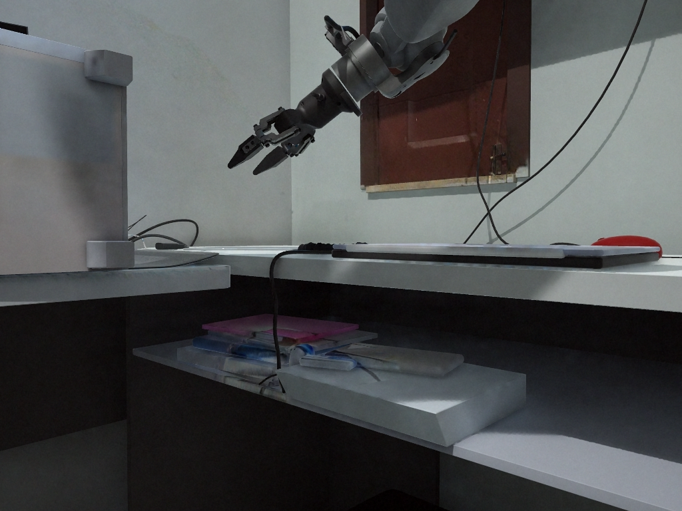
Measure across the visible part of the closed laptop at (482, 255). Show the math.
Physical size ≈ 41.5 cm
Edges: (331, 253), (658, 258)
Size in pixels = sqrt((658 - 331)^2 + (258 - 253)^2) = 327 px
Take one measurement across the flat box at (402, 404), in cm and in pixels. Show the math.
Physical size ≈ 27.8 cm
Edges: (317, 405), (526, 404)
Size in pixels = sqrt((526 - 317)^2 + (405 - 404)^2) = 209 px
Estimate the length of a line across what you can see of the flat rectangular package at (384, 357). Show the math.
Physical size ≈ 18.8 cm
Edges: (329, 351), (457, 366)
Size in pixels = sqrt((457 - 329)^2 + (366 - 351)^2) = 129 px
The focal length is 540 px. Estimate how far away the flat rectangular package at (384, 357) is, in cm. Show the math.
Depth = focal length * physical size / size in pixels = 540 * 18.8 / 129 = 78.7 cm
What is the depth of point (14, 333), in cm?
113.0
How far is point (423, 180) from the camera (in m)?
1.398
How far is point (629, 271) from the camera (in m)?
0.513
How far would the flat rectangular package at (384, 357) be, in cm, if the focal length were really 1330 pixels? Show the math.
Depth = focal length * physical size / size in pixels = 1330 * 18.8 / 129 = 193.8 cm
